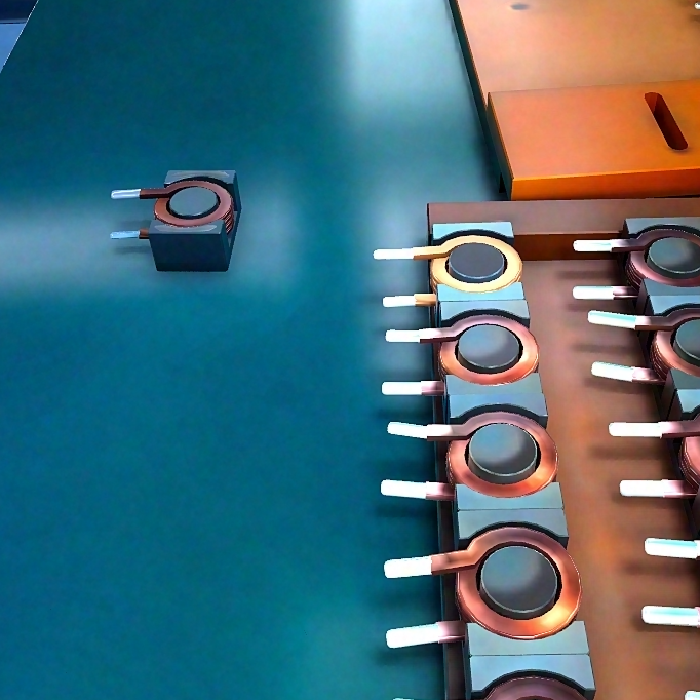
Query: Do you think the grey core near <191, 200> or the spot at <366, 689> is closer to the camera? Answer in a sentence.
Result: When the grey core near <191, 200> and the spot at <366, 689> are compared by distance to the camera, the closer is the spot at <366, 689>.
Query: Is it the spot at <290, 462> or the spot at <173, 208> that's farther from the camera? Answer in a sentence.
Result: Of the spot at <290, 462> and the spot at <173, 208>, the camera is farther from the spot at <173, 208>.
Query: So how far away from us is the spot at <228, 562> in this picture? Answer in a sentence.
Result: The spot at <228, 562> lies at roughly 0.223 metres from the camera.
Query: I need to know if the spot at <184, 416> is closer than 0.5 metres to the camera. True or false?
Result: true
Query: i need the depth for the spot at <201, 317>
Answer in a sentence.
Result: From the viewpoint of this photo, the spot at <201, 317> is 0.282 metres away.
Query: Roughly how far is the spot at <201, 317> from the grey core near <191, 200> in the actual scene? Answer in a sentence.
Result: The Euclidean distance from the spot at <201, 317> to the grey core near <191, 200> measures 0.040 metres.
